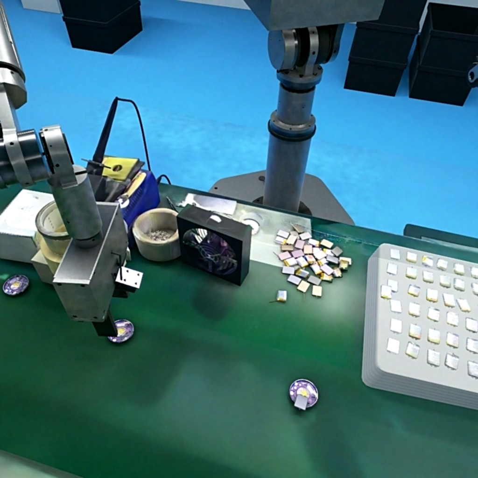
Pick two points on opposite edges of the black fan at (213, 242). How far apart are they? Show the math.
Physical size: about 14.0 cm
Edge pixels: (177, 227), (249, 257)
Size in pixels = sqrt((249 - 177)^2 + (257 - 227)^2) = 78 px
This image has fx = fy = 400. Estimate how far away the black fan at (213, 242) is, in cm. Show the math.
Distance = focal length * physical size / size in pixels = 400 * 14.0 / 78 = 71.8 cm
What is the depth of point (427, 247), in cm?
83.6
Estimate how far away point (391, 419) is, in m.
0.59
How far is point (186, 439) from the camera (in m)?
0.57
